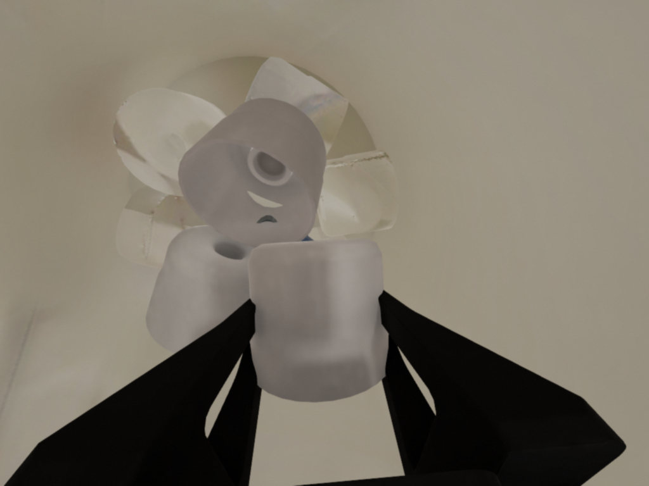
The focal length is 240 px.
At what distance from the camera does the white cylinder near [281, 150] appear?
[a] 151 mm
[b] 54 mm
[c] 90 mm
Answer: [c] 90 mm
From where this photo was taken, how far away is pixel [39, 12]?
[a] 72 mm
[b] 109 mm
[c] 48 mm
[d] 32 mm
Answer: [a] 72 mm
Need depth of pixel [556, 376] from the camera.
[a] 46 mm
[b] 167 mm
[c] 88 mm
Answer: [c] 88 mm
